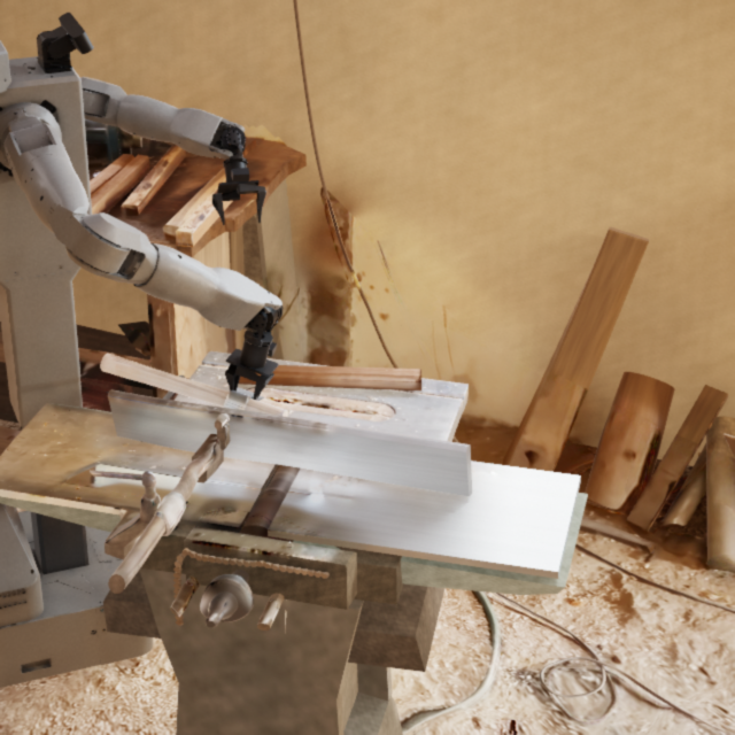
Give me the direct distance from the leaning timber @ (x=539, y=450) to the spot at pixel (x=209, y=414). [feet]
Answer: 5.8 ft
Distance of the light wooden rod @ (x=162, y=377) from the lens (feet)?
Answer: 11.5 ft
Which would the camera see as farther away: the planer fence @ (x=322, y=453) or the short plank @ (x=689, y=431)?
Answer: The short plank
Along the viewing direction, how far away is the leaning timber @ (x=539, y=450) (feet)?
Answer: 16.0 ft
Depth of the wooden handle blank @ (x=360, y=378) from the viewer (feet)?
Answer: 12.0 ft
How far off is the spot at pixel (x=35, y=170) from whoever took this picture (feet)?
Answer: 10.6 ft
Between the light wooden rod @ (x=162, y=377) and the wooden handle blank @ (x=360, y=378), how far is it (feet)?
Answer: 1.5 ft
